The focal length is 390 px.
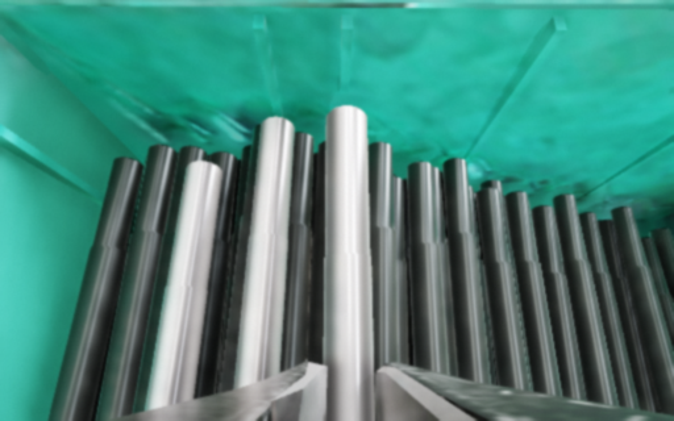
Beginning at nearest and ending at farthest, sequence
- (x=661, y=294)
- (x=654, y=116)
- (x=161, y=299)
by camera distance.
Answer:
(x=161, y=299)
(x=654, y=116)
(x=661, y=294)

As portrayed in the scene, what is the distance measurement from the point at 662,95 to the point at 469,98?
62 millimetres

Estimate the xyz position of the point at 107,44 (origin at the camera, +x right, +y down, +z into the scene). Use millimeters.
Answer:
(-61, -44, 103)

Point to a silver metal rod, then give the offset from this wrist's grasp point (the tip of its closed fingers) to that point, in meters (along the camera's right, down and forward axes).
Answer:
[253, 363], offset (-0.021, 0.004, 0.008)

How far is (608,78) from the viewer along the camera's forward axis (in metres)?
0.117

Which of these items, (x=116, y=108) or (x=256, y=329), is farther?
(x=116, y=108)

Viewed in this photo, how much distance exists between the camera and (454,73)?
0.375 ft

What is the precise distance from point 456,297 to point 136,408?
10.2 cm

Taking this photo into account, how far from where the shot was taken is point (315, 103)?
0.127 meters

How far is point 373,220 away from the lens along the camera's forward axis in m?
0.122

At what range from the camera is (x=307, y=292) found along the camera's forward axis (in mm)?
107

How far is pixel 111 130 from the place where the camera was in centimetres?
14.0

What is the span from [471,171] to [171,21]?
0.130 m

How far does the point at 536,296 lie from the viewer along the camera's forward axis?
15.0 cm

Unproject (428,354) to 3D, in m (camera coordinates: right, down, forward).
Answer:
(0.027, 0.043, 0.117)

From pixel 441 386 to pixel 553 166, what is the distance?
0.510ft

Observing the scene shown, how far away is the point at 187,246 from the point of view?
100mm

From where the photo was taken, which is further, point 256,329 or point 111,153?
point 111,153
